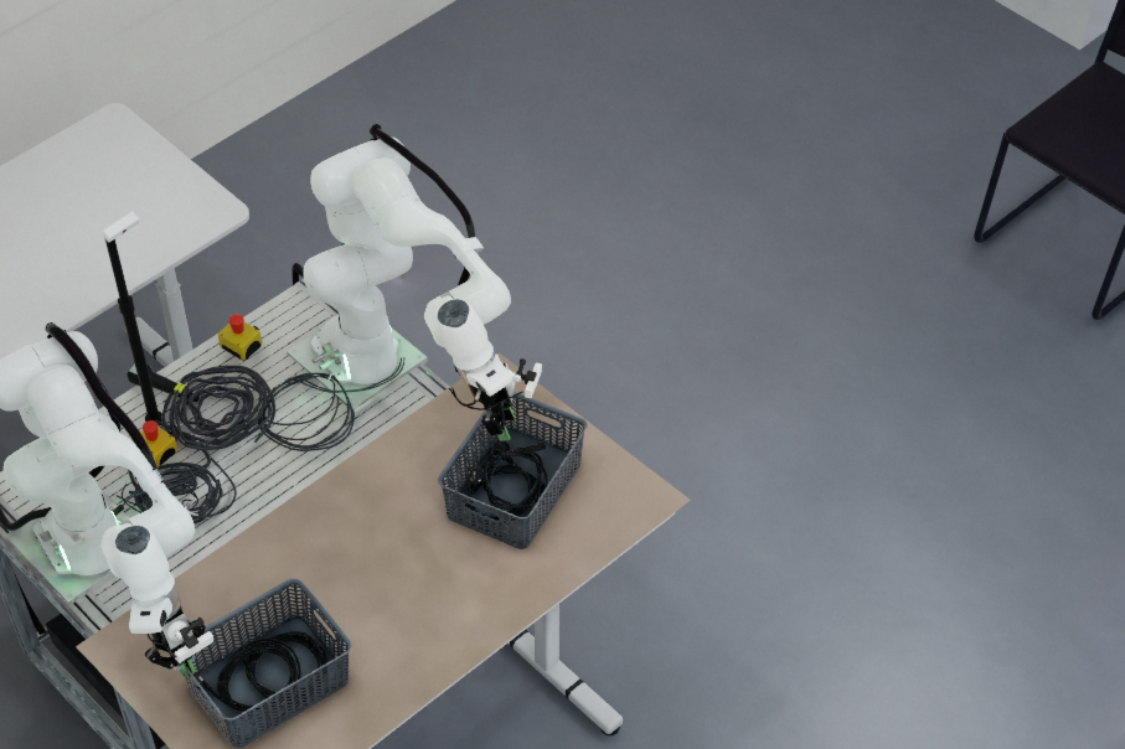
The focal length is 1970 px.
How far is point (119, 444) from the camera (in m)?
3.817
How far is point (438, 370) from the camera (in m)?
5.766
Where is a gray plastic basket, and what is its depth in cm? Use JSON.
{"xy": [249, 727], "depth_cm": 392.7}
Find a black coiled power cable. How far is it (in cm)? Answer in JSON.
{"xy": [479, 471], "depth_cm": 432.1}
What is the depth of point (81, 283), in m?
4.893
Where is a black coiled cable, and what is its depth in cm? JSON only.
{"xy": [274, 650], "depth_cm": 405.6}
